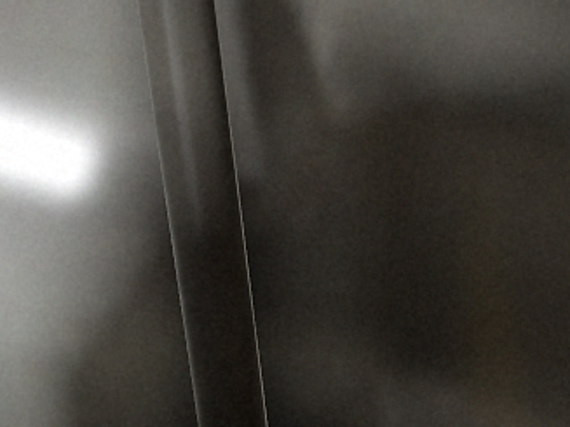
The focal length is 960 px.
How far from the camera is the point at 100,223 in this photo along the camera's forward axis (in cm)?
10.1

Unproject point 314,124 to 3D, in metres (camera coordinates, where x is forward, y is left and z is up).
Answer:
(0.097, -0.003, 0.009)

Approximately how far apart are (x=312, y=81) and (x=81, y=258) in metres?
0.031

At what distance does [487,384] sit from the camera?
0.348 feet

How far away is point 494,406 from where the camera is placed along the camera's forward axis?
107 mm

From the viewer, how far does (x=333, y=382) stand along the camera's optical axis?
4.19 inches

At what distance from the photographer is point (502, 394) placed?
10.6 cm

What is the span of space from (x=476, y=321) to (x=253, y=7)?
41 millimetres

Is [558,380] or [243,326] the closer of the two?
[243,326]

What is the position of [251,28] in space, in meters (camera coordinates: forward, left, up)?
(0.094, 0.003, 0.018)

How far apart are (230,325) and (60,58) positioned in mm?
33

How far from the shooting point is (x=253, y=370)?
0.086 meters

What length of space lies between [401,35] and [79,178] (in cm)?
3.6

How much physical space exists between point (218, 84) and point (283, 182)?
0.073 feet

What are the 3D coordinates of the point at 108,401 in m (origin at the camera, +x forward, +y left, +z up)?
(0.107, 0.019, -0.021)

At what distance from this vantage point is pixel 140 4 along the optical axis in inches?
3.04

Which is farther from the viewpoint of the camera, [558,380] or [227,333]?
[558,380]

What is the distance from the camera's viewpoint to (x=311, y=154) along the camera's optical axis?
98mm

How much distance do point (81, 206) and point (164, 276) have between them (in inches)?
0.45

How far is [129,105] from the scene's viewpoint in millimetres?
97
